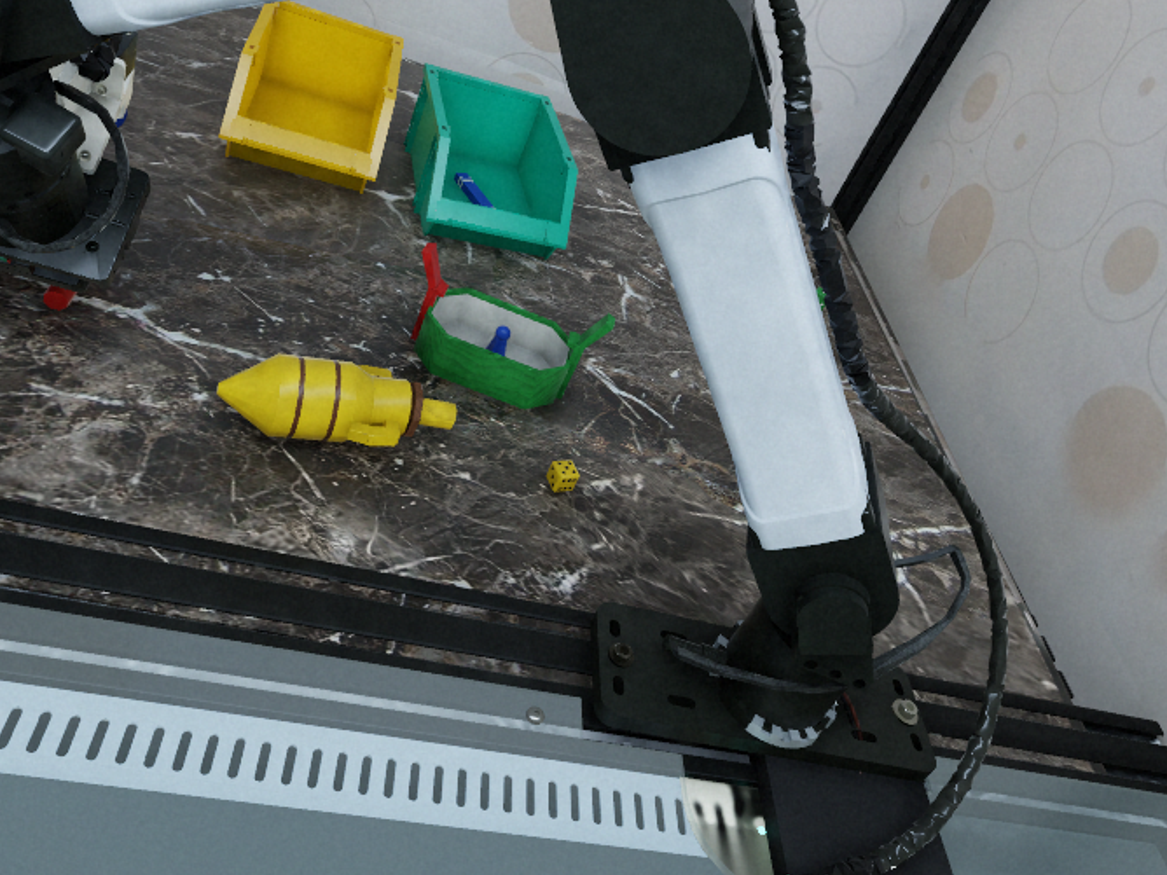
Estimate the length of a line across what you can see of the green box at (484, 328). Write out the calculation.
True size ≈ 11.3 cm
Edge pixels: (423, 304), (576, 366)
Size in the image = √((576 − 423)² + (366 − 304)²) = 165 px
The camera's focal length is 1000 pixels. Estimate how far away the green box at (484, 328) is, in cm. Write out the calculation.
Distance = focal length × true size ÷ size in the image = 1000 × 11.3 ÷ 165 = 68.5 cm
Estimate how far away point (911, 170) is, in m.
1.197
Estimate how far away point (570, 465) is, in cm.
63.8
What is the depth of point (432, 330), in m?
0.671
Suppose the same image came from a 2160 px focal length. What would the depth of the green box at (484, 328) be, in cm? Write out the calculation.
Distance = focal length × true size ÷ size in the image = 2160 × 11.3 ÷ 165 = 147.9 cm
